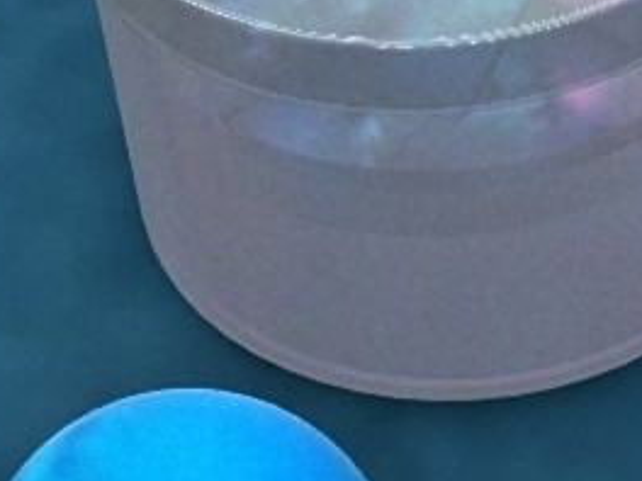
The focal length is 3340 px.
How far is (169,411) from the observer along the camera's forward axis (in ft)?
1.28

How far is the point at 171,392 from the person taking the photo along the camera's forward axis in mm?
396

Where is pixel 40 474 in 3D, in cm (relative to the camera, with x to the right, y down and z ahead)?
(-3.2, 2.7, 38.9)

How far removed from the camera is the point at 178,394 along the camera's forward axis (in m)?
0.40

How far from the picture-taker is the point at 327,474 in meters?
0.39

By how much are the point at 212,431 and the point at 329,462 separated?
15 millimetres

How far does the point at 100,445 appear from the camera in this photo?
386mm

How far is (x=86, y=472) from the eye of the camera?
0.38 m

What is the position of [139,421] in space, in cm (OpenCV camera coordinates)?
(-2.1, 2.1, 38.8)

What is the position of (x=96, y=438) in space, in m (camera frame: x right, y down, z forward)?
(-0.026, 0.023, 0.388)

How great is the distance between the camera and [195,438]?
1.260ft

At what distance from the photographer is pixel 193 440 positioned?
384 millimetres

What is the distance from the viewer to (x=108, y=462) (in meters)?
0.38
